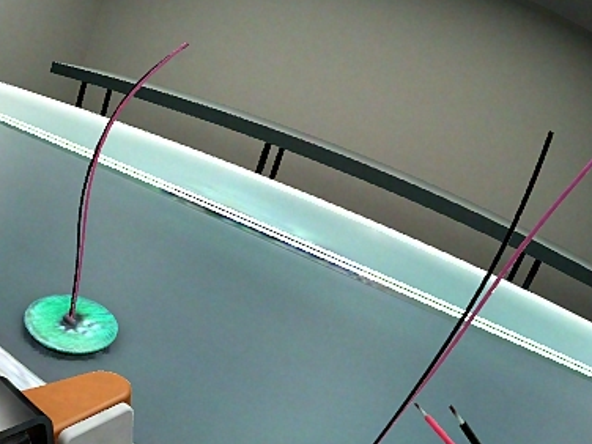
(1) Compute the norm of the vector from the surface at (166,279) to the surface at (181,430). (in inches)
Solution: 6.4 inches
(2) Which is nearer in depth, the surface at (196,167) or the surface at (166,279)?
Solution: The surface at (166,279)
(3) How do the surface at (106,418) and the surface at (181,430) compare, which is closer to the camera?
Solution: The surface at (106,418)
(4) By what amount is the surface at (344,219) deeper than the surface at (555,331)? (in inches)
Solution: 7.4 inches
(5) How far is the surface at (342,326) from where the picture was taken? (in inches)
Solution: 14.3 inches
